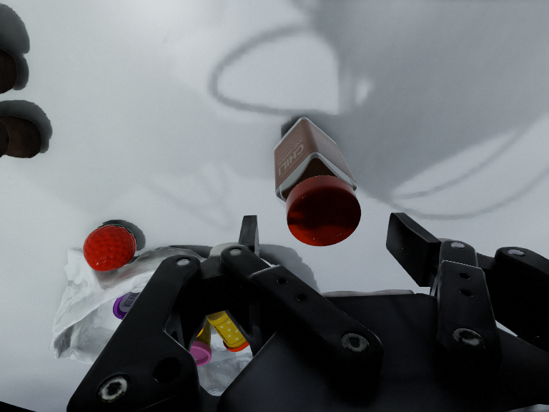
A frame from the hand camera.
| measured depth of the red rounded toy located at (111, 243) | 27 cm. |
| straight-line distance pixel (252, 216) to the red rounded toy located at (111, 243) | 20 cm. |
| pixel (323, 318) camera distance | 7 cm. |
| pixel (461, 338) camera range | 6 cm. |
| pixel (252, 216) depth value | 15 cm. |
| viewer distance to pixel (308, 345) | 7 cm. |
